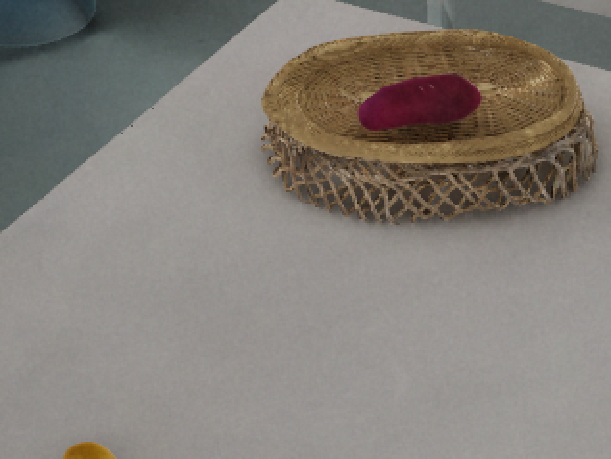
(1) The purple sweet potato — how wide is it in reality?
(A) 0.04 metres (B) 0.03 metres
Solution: A
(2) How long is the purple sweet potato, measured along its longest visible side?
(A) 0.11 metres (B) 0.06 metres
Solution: A
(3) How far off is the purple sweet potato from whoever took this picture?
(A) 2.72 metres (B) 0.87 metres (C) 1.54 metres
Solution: C
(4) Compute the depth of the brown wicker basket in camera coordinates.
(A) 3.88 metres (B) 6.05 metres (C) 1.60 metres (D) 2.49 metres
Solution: C
